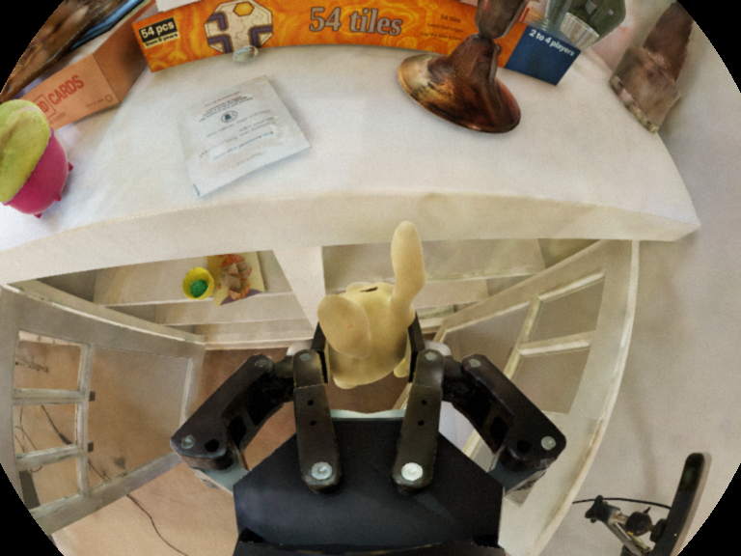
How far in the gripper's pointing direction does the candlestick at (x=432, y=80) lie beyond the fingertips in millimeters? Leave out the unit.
49
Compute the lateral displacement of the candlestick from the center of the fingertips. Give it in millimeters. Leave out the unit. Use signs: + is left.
-40
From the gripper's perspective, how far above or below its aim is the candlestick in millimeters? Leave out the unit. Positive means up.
+144
